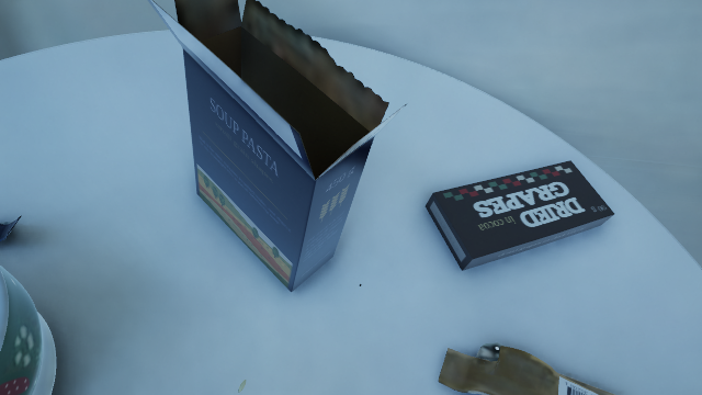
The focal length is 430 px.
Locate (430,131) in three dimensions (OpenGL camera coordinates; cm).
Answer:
(7.7, 6.4, -41.7)

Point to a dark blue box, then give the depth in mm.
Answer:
(244, 106), 207 mm

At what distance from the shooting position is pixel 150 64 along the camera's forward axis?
397 mm

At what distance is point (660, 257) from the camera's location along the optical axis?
380 millimetres

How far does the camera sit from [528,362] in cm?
27.7

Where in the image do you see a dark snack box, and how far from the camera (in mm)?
[478,230], 332 mm

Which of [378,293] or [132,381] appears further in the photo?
[378,293]

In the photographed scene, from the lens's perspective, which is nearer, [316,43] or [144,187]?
[316,43]

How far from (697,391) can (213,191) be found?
0.375 meters

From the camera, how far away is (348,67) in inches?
17.72

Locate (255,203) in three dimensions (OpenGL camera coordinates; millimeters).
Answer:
(-58, -4, -259)

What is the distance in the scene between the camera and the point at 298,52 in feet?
0.750

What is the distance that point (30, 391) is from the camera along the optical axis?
7.52 inches

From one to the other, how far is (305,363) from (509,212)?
7.82 inches

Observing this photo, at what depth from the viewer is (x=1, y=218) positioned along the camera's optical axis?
28.6cm

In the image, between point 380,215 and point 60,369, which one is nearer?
point 60,369

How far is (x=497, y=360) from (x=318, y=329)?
11.8 cm

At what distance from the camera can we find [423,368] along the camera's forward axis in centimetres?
28.2

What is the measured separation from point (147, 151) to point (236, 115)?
0.157 m
